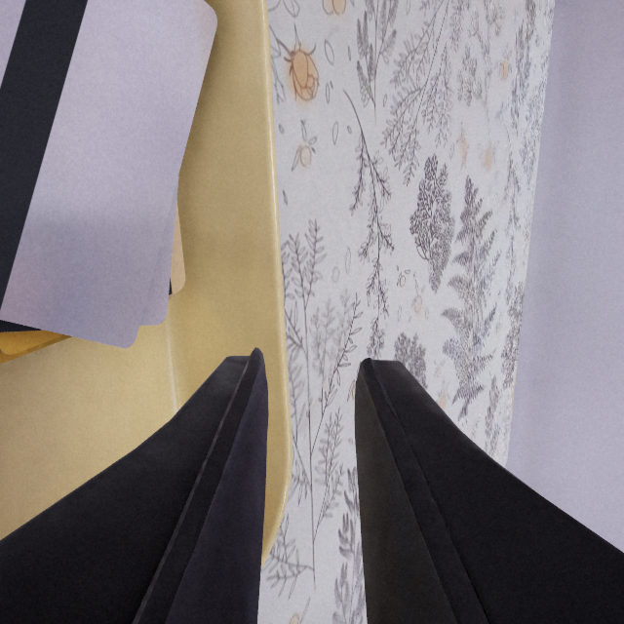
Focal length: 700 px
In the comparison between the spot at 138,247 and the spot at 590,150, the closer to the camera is the spot at 138,247.
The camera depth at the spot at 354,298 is 0.32 m.
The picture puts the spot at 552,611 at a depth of 0.05 m.
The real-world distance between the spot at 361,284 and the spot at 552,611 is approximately 0.28 m.
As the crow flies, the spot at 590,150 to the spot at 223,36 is 0.44 m.
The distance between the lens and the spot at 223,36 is 0.18 m.
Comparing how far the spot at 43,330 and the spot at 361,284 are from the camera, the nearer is the spot at 43,330.
